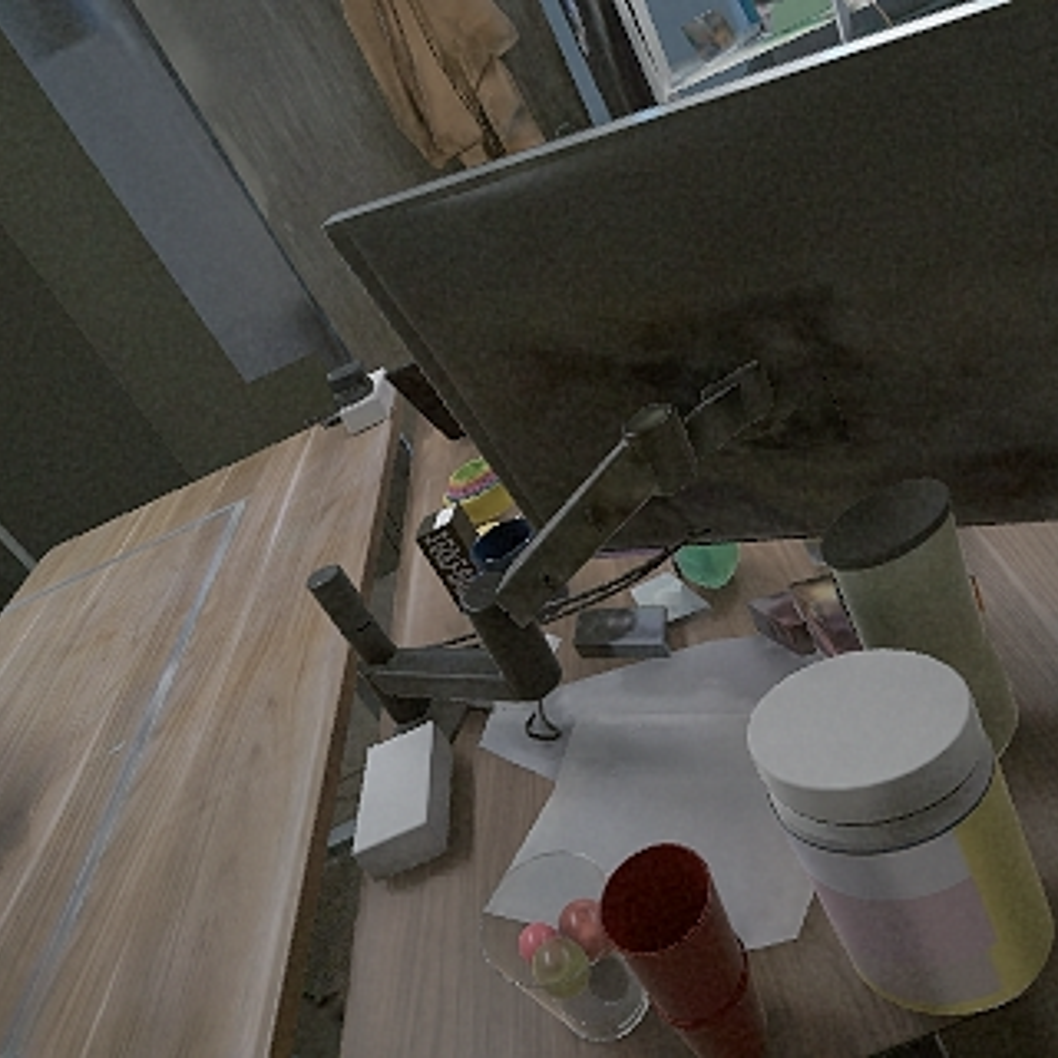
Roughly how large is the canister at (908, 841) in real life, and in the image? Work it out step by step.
True size ≈ 21.6 cm
Edges: (835, 658), (976, 1010)
Apparent size = √((976 − 835)² + (1010 − 658)²) = 379 px
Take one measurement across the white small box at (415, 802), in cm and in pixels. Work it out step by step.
True size ≈ 8.3 cm
Edges: (360, 799), (449, 804)
Apparent size = √((449 − 360)² + (804 − 799)²) = 89 px
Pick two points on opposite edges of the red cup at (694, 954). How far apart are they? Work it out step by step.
True size ≈ 6.4 cm
Edges: (638, 981), (737, 935)
Apparent size = √((737 − 638)² + (981 − 935)²) = 109 px
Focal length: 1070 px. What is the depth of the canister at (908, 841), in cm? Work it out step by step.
Depth = focal length × true size / apparent size = 1070 × 21.6 / 379 = 61.0 cm
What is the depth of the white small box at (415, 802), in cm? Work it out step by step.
Depth = focal length × true size / apparent size = 1070 × 8.3 / 89 = 99.8 cm
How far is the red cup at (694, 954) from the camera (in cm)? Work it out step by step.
Depth = focal length × true size / apparent size = 1070 × 6.4 / 109 = 62.8 cm
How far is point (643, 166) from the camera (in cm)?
68.7
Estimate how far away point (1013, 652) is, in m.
0.852
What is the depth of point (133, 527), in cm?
189.4
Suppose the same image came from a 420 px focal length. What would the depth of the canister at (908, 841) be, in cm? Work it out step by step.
Depth = focal length × true size / apparent size = 420 × 21.6 / 379 = 23.9 cm
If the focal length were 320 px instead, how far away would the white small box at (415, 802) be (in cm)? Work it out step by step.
Depth = focal length × true size / apparent size = 320 × 8.3 / 89 = 29.8 cm
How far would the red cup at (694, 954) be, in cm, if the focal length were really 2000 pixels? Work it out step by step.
Depth = focal length × true size / apparent size = 2000 × 6.4 / 109 = 117.4 cm
